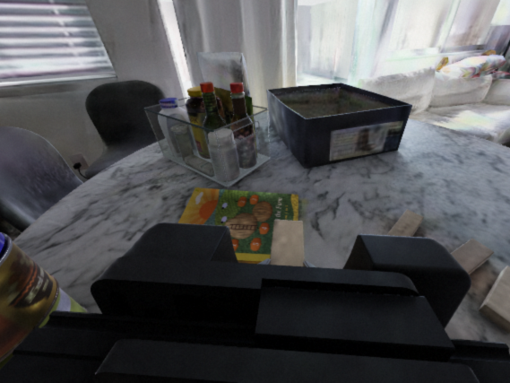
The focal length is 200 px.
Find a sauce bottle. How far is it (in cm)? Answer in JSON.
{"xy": [241, 106], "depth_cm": 39.8}
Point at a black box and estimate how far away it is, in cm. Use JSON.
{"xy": [369, 117], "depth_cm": 44.9}
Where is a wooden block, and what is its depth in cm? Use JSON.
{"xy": [286, 248], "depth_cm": 15.5}
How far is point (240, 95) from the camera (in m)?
0.387
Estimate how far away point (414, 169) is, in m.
0.456
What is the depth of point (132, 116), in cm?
125.8
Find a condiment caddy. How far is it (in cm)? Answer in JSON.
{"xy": [230, 162], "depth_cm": 39.6}
